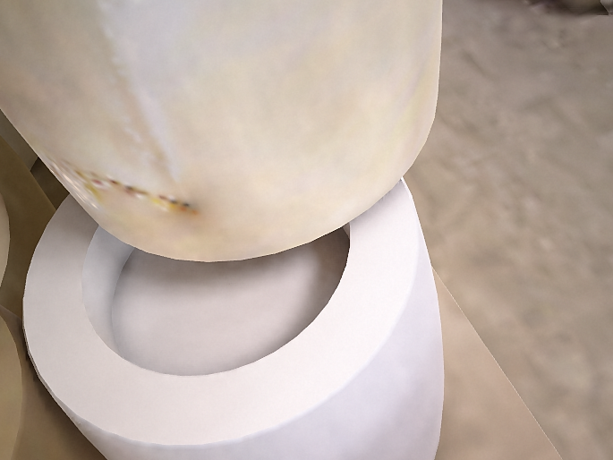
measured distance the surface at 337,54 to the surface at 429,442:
15.9 cm
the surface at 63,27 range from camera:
13.8 cm
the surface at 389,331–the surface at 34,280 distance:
11.3 cm
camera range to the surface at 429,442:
25.9 cm
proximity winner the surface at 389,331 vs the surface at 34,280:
the surface at 389,331
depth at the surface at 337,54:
15.8 cm
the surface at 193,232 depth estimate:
19.5 cm
